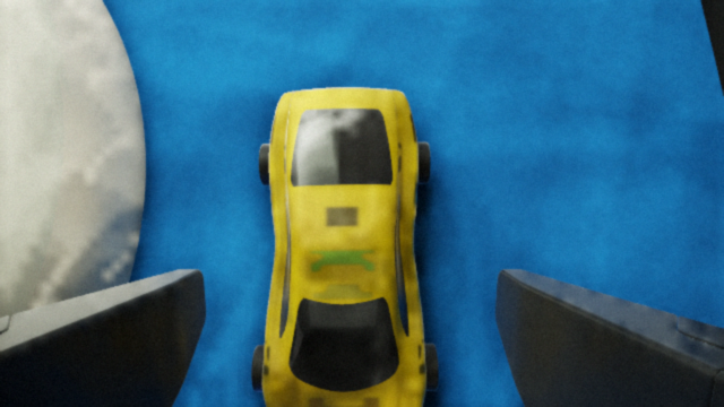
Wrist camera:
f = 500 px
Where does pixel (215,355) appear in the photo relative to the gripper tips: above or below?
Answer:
below
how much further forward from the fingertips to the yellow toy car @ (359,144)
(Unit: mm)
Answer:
12 millimeters
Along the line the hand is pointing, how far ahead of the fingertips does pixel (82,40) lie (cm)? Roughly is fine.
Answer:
3 centimeters
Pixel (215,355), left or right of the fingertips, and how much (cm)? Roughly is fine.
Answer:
3 centimeters left
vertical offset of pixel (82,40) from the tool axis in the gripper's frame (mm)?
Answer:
50 millimeters up
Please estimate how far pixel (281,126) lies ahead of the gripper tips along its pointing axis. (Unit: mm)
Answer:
18 millimeters
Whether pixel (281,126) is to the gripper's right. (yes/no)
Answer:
no
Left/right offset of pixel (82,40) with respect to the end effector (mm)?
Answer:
61 millimeters left
